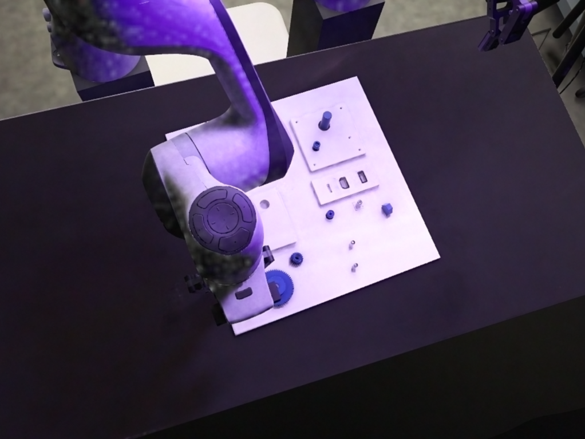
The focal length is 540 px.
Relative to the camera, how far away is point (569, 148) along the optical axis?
1.046 metres

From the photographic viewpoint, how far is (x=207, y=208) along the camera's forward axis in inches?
21.44

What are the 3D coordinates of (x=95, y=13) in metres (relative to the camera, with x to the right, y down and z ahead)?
(-0.157, -0.165, 0.429)

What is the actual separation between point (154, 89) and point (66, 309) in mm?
428

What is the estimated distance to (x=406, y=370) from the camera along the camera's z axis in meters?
1.628

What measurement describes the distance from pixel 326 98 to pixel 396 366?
94.1 cm

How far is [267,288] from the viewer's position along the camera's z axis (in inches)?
26.65

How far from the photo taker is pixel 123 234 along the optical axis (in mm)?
926

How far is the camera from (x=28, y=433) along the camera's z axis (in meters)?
0.826

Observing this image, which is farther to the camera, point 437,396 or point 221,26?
point 437,396

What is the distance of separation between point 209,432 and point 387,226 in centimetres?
92.1

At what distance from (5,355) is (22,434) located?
0.126 metres

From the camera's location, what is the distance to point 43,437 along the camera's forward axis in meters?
0.826

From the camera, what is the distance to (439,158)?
1.017 metres

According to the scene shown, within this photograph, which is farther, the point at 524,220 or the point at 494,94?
the point at 494,94

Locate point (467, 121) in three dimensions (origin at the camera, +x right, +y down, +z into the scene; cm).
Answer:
(34.1, -19.2, 104.5)

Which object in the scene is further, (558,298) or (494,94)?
(494,94)
